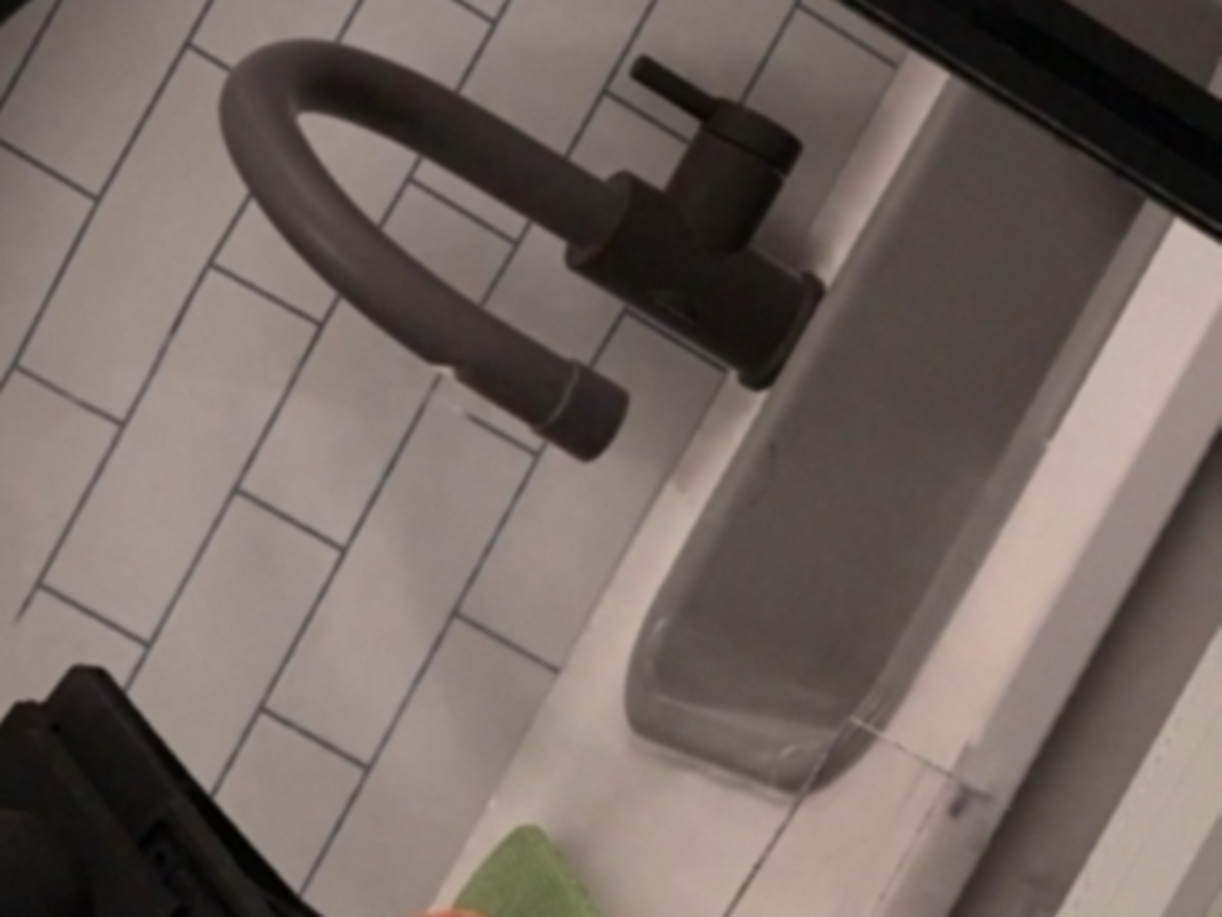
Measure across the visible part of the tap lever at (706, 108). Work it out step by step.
True size ≈ 5.4 cm
Edge pixels: (631, 66), (798, 160)
Size in the image = √((798 - 631)² + (160 - 66)²) = 192 px
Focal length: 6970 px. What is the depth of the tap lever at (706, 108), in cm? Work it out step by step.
Depth = focal length · true size / size in the image = 6970 · 5.4 / 192 = 196.0 cm
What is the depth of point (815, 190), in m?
2.00
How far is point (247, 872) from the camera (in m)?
1.75
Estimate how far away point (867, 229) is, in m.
1.94
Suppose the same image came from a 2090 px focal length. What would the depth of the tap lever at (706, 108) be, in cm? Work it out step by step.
Depth = focal length · true size / size in the image = 2090 · 5.4 / 192 = 58.8 cm
